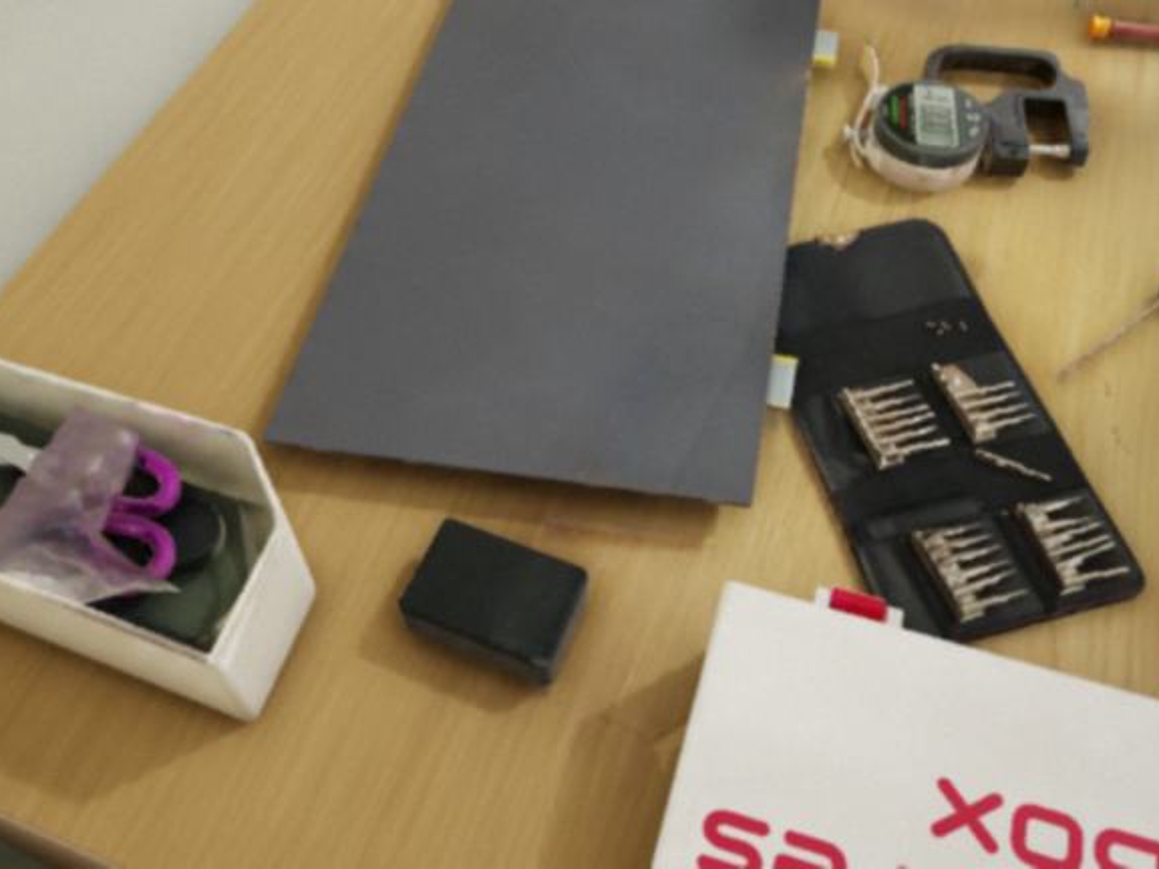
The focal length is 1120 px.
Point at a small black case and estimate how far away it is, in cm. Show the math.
Location: (475, 598)
Endpoints: (418, 567), (573, 631)
Size in the image = √((573 - 418)² + (631 - 567)²) = 168 px
Actual size ≈ 6.3 cm
Distance from the camera = focal length × actual size / size in the image = 1120 × 6.3 / 168 = 42.0 cm
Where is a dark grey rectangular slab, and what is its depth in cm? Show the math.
Location: (554, 210)
Endpoints: (366, 198), (786, 254)
Size in the image = √((786 - 366)² + (254 - 198)²) = 424 px
Actual size ≈ 19.9 cm
Distance from the camera = focal length × actual size / size in the image = 1120 × 19.9 / 424 = 52.6 cm
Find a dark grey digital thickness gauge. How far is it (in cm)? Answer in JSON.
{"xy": [946, 119], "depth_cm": 55.1}
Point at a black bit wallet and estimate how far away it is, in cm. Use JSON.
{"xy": [876, 288], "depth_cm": 51.5}
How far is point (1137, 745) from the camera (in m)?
0.346
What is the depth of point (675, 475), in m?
0.446
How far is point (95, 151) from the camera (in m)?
0.574
